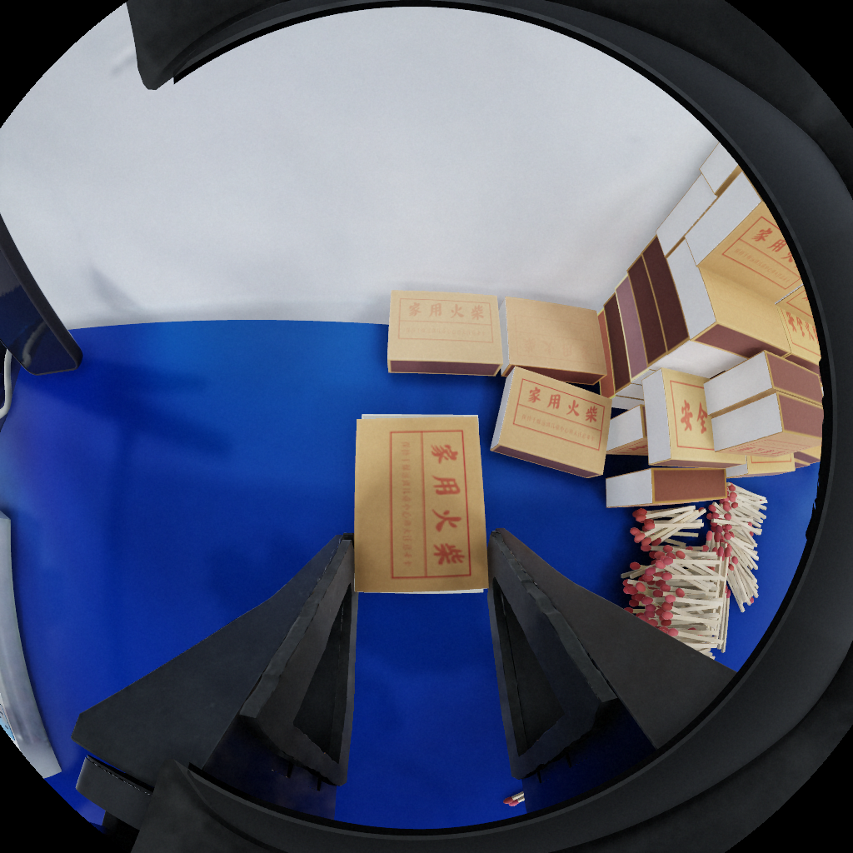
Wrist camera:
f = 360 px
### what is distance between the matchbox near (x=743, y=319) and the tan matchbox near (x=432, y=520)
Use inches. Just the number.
4.8

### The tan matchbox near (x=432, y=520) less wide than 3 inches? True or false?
True.

